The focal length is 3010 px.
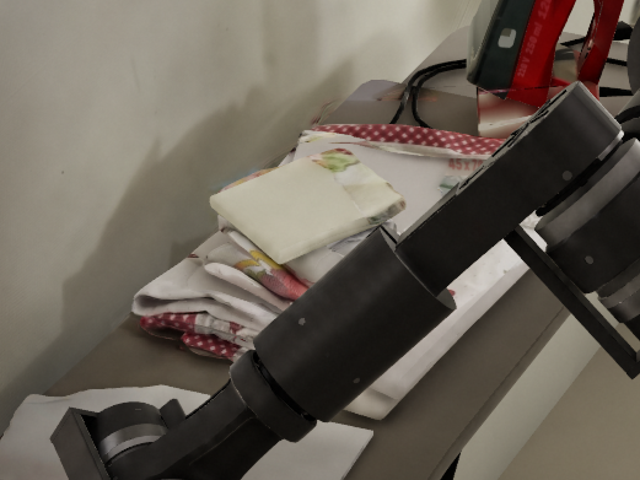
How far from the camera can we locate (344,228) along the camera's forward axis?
2.930m

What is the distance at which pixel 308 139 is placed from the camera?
10.640 feet

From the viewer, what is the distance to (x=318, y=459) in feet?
9.224

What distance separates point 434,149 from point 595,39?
0.219m

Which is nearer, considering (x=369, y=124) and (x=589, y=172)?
(x=589, y=172)

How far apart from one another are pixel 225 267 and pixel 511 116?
440 millimetres

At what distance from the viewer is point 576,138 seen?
208.8cm

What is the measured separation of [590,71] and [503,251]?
331 millimetres

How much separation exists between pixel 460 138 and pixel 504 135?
0.085 meters

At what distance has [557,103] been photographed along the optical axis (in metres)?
2.100

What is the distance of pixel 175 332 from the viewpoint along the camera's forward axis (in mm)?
2989

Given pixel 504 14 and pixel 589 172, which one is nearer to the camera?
pixel 589 172

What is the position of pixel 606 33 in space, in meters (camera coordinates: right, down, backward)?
(0.309, -0.223, -3.245)

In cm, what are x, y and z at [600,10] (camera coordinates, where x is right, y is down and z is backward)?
(30.1, -24.7, -323.1)

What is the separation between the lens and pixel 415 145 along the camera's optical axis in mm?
3209

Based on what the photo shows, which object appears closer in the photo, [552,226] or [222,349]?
[552,226]

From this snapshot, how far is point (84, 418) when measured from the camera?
7.306ft

